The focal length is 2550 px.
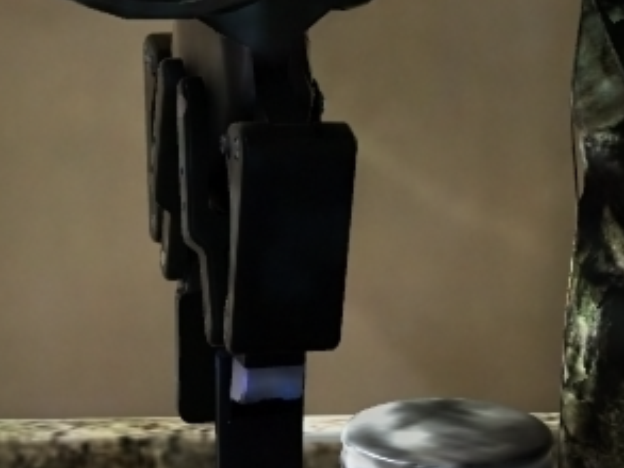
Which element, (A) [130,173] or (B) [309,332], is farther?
(A) [130,173]

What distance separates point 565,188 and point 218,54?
0.36 m

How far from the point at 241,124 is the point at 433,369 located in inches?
15.49

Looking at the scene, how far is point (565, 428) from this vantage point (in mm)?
858

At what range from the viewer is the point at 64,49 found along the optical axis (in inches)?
36.94

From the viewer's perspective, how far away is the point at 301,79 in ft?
2.03

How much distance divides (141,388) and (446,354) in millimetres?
117

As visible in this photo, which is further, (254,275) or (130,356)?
(130,356)

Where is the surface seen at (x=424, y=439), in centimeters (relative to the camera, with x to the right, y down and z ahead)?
(1.5, 2.8, 34.9)

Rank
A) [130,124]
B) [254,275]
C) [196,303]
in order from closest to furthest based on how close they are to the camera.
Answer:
1. [254,275]
2. [196,303]
3. [130,124]

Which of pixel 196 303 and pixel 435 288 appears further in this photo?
pixel 435 288

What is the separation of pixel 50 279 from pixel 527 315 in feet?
0.60

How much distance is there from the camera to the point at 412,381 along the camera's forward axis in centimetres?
97.8

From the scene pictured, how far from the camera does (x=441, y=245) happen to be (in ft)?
3.17

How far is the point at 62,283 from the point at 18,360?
0.113ft

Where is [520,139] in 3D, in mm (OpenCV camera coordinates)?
(78, -36, 956)

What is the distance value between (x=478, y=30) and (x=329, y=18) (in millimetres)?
56

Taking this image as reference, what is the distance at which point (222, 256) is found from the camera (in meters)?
0.64

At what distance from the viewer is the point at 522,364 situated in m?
0.98

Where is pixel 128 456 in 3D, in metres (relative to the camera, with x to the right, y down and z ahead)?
(-0.069, 0.083, 0.959)

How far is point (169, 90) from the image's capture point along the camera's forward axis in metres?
0.66

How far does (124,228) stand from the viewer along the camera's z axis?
95.7 centimetres

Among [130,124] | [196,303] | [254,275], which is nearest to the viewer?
[254,275]
